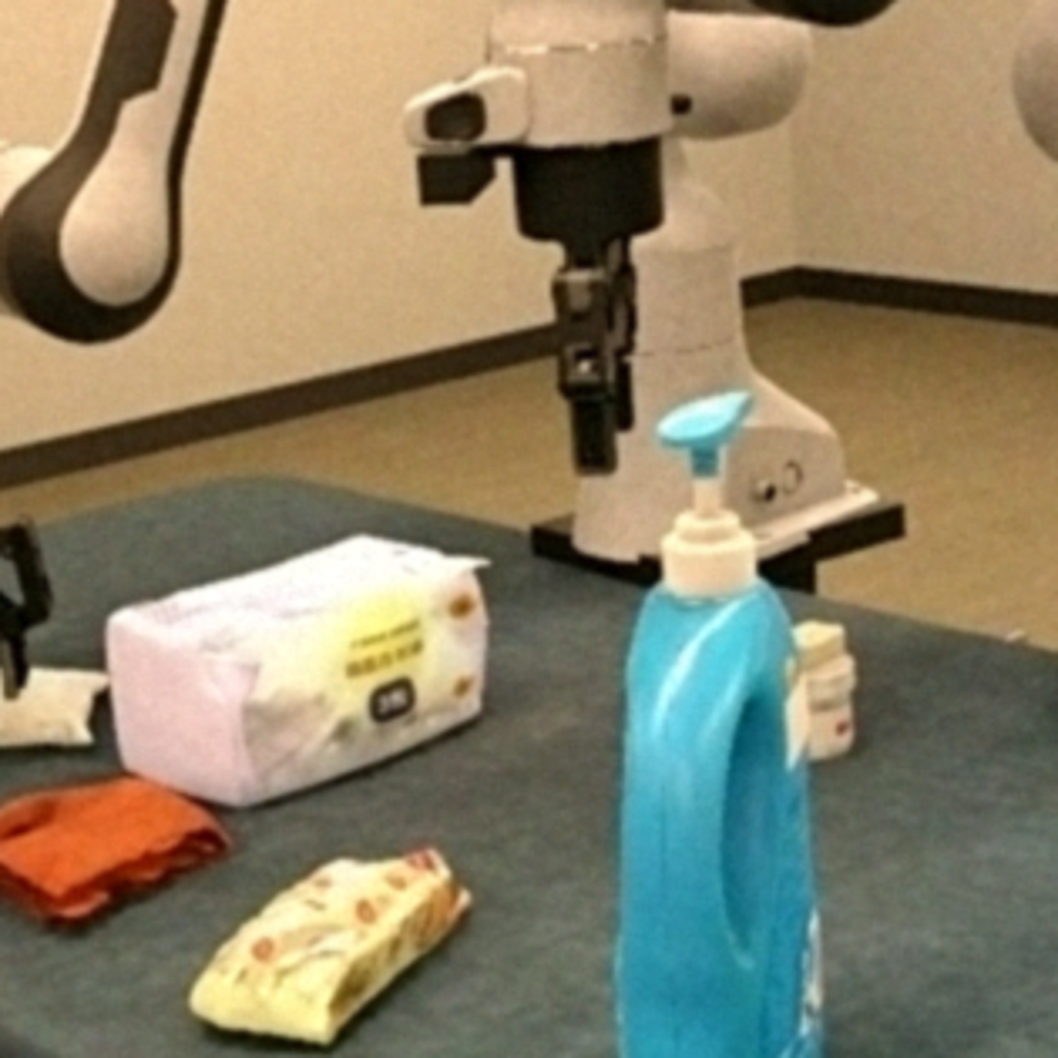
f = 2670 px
Query: Camera-to-large plastic pack located at 303,710 range?
a. 2.2 feet b. 1.0 feet c. 0.5 feet d. 4.7 feet
Result: d
Query: Given the blue pump bottle located at 686,1039 and the packet located at 344,908, return the one closer to the camera.
a. the packet b. the blue pump bottle
Result: b
Query: how long is the thing, the large plastic pack located at 303,710
a. 1.3 feet b. 0.7 feet
Result: b
Query: Next, the distance between the packet located at 344,908 and the blue pump bottle located at 686,1039.
a. 0.5 feet b. 0.9 feet
Result: b
